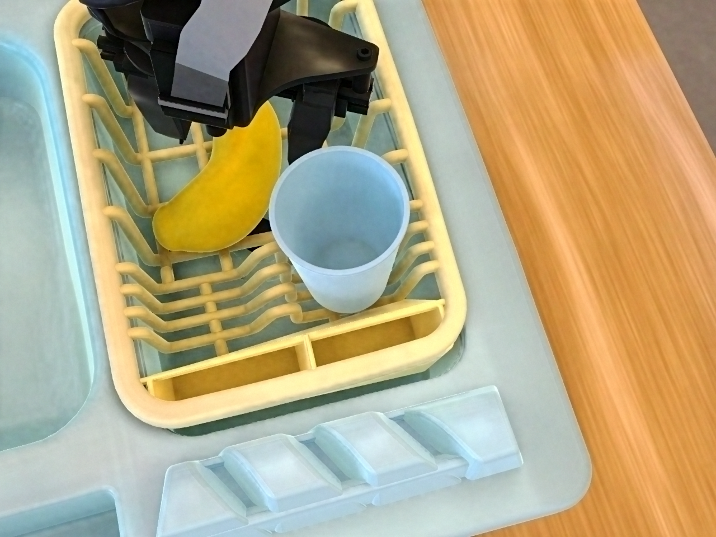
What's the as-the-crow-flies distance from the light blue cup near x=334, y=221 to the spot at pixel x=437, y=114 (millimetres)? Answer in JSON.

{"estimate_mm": 64}

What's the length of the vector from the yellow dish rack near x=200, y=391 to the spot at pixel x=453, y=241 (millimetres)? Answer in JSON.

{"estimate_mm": 115}

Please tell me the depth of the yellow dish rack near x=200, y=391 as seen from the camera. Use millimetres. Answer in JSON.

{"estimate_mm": 338}

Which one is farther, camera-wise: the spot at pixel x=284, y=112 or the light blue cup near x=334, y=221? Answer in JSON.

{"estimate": "spot at pixel x=284, y=112"}

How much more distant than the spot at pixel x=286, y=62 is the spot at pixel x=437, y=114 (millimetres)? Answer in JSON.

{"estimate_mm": 72}

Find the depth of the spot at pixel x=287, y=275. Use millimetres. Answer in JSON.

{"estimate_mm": 339}

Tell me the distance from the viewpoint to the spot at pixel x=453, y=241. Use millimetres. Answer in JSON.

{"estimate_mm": 337}

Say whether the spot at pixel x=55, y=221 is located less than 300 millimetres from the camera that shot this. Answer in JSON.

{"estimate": false}

